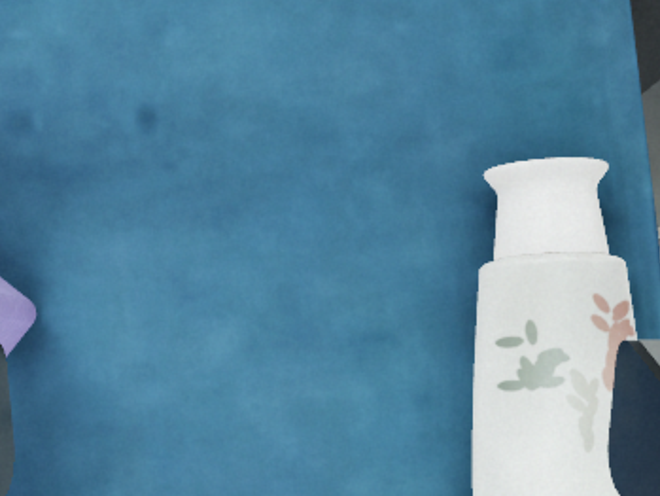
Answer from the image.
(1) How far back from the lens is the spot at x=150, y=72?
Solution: ~11.1 inches.
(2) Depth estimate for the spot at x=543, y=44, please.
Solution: ~11.3 inches.
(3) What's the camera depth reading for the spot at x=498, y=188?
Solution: ~10.3 inches.
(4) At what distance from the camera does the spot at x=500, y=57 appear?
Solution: ~11.3 inches.
